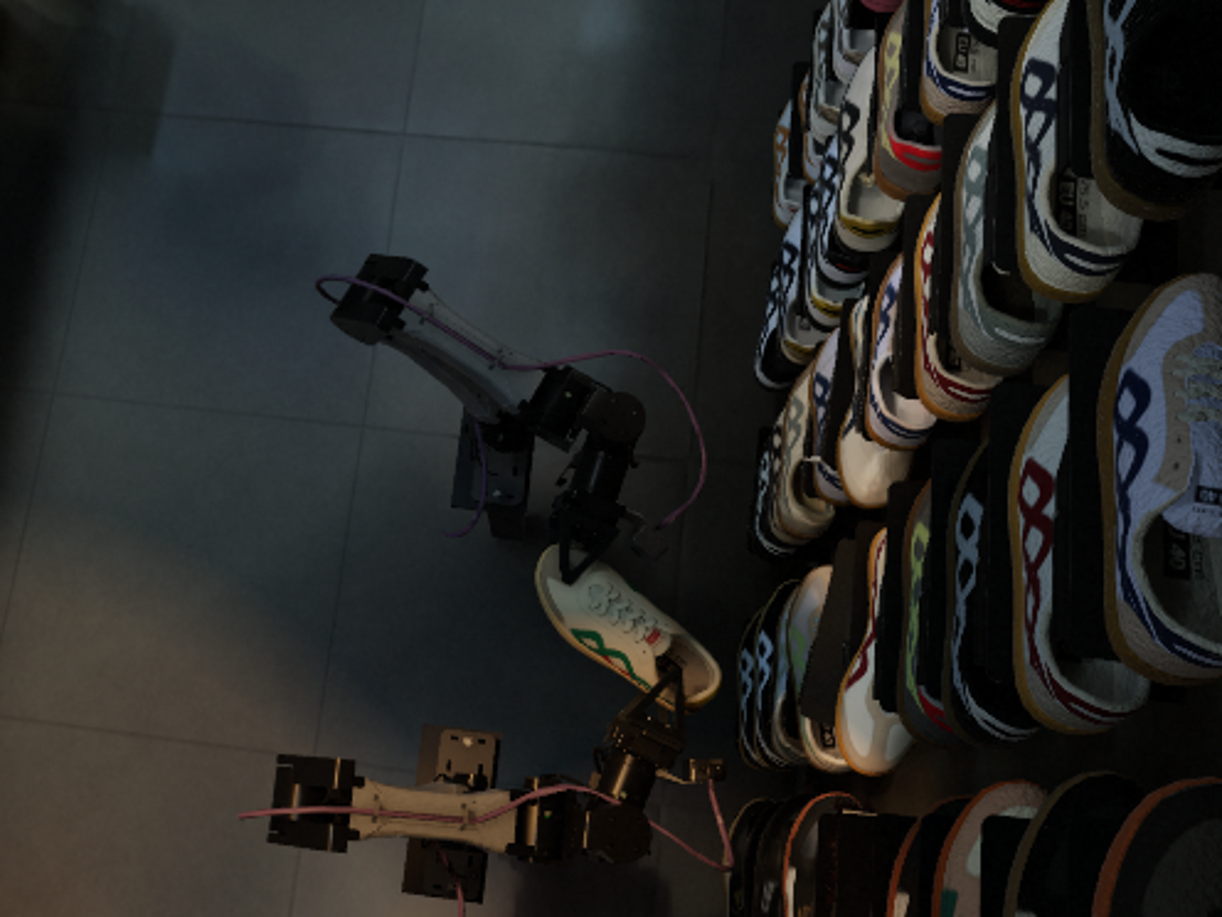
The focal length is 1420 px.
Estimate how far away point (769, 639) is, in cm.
206.0
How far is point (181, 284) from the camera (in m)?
2.748
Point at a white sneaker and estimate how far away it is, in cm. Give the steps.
Location: (624, 632)
Edge pixels: (539, 562), (706, 702)
Size in pixels = sqrt((706 - 539)**2 + (702 - 562)**2) = 218 px
Physical size ~ 23.6 cm
Depth = focal length * physical size / size in pixels = 1420 * 23.6 / 218 = 153.7 cm
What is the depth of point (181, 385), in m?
2.688
